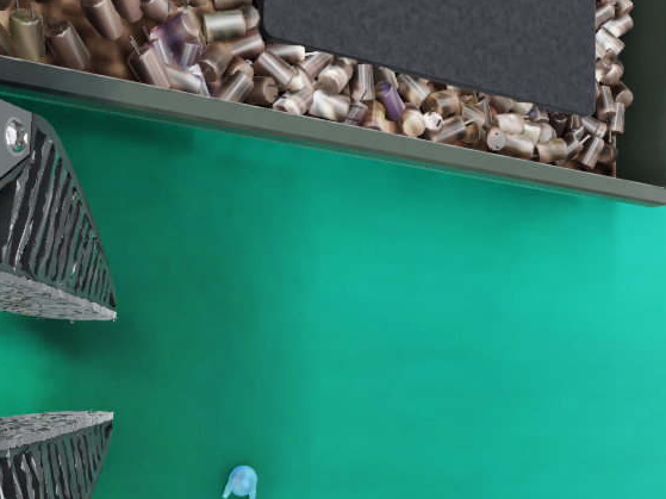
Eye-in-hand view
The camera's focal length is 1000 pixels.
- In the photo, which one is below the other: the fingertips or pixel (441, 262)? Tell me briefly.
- The fingertips appear below pixel (441, 262) in the photo.
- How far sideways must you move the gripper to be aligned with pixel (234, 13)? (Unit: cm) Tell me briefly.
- Looks like 2.0 centimeters right.
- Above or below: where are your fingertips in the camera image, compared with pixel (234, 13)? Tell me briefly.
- The fingertips appear below pixel (234, 13) in the camera image.
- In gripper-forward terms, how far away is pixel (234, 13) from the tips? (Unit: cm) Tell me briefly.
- 2.3 centimeters from the fingertips.
